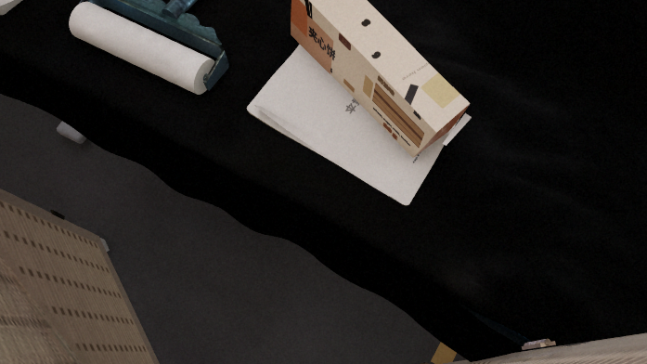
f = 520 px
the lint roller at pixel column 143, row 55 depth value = 22.7 in
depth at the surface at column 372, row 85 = 21.1 in
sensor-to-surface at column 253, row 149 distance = 22.6 in
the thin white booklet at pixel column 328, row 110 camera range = 23.2 in
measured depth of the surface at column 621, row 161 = 22.2 in
